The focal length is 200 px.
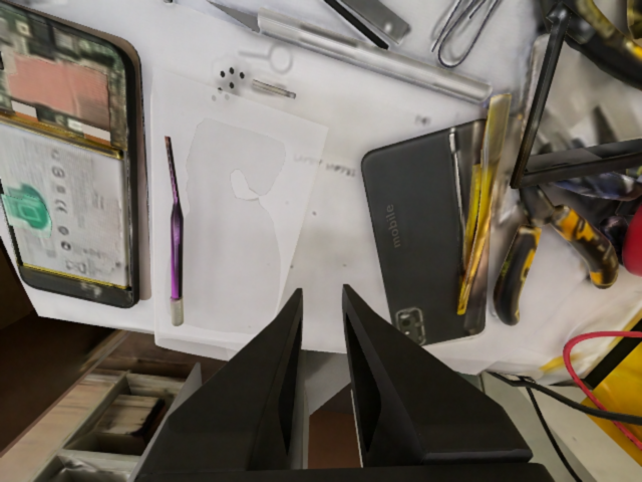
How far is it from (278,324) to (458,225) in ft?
0.42

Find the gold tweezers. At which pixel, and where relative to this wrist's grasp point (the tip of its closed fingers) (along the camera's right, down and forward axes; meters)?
[501, 109], offset (0.092, -0.097, -0.009)

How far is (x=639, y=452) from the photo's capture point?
6.21 inches

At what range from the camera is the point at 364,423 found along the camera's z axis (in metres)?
0.08

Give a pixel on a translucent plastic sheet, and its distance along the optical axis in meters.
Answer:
(252, 158), 0.110 meters

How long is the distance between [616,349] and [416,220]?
0.790ft

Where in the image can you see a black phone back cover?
(406,228)

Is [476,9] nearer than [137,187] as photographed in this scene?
Yes

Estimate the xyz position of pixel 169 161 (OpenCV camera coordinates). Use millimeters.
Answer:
(-79, -42, 107)

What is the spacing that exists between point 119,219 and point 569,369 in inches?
14.40

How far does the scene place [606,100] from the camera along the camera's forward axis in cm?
10.6

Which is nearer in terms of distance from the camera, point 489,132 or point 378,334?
point 378,334

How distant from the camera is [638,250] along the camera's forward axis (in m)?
0.12

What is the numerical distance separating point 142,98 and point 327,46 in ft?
0.33

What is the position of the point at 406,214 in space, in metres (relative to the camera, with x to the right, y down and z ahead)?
(0.055, -0.017, 0.131)

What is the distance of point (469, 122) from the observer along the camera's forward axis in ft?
0.37

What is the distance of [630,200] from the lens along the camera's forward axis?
4.95 inches

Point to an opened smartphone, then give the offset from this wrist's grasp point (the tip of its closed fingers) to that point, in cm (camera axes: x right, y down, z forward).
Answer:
[52, 180], offset (-15.4, -6.5, 0.3)

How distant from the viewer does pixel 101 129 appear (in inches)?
4.26

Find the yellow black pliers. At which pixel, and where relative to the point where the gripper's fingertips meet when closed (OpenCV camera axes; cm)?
(539, 203), offset (13.3, -5.3, 1.2)

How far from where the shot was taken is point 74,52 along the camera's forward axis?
9.6 cm

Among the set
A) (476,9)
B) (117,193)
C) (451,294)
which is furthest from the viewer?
(451,294)
